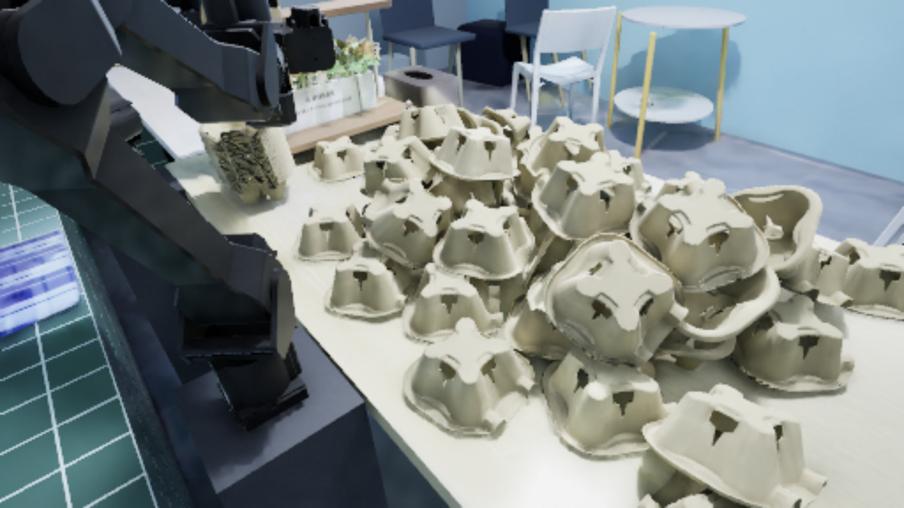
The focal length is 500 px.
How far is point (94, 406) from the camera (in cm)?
88.5
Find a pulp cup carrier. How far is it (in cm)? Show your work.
Location: (551, 201)
Edge pixels: (538, 211), (635, 187)
Span in pixels = sqrt((635 - 538)**2 + (211 - 187)**2) = 100 px
Actual span ~ 9.9 cm
Depth = focal length * actual span / span in pixels = 500 * 9.9 / 100 = 49.5 cm
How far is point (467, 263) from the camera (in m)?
0.556
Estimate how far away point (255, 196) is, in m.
0.801
